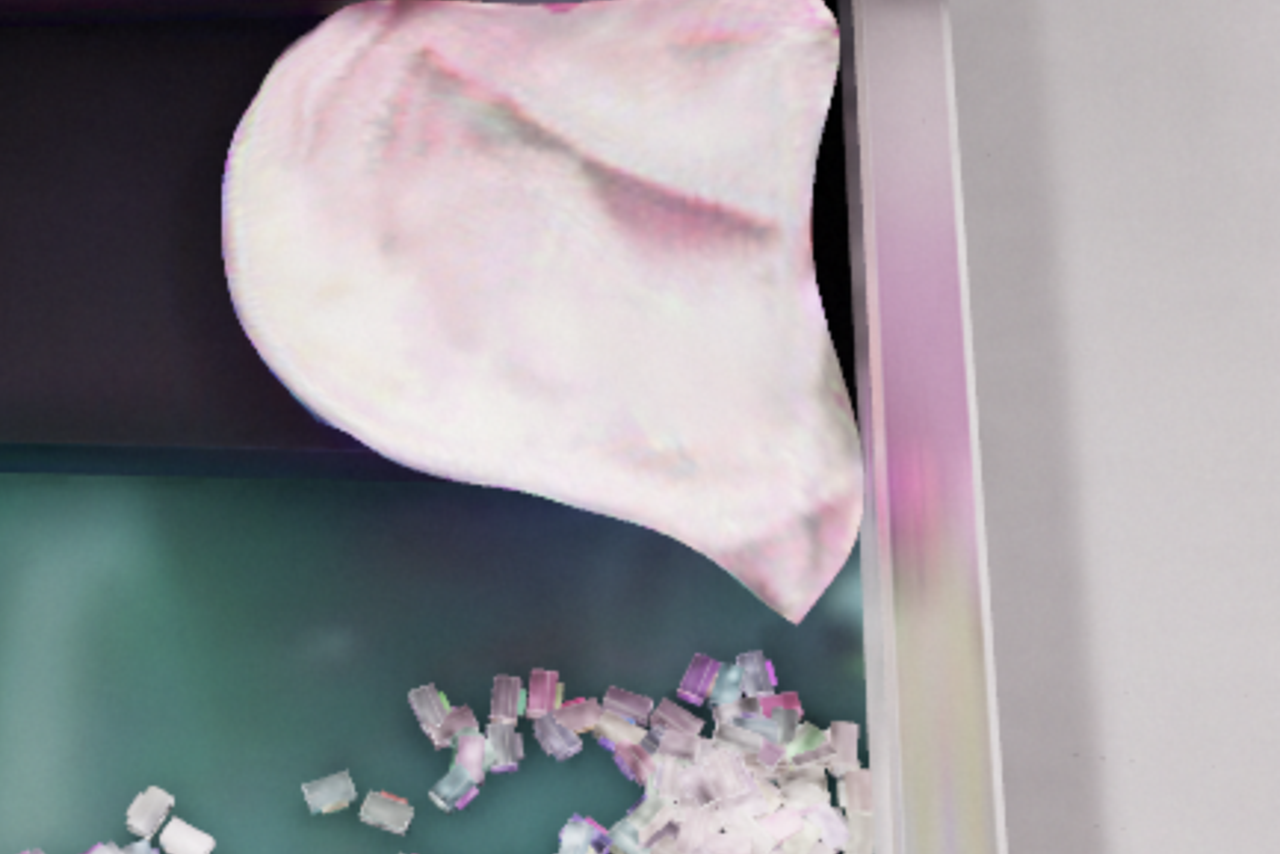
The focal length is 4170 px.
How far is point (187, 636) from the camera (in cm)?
84.8
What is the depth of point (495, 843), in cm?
82.2
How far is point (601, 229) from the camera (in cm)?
83.6
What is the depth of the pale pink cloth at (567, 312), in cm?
84.7
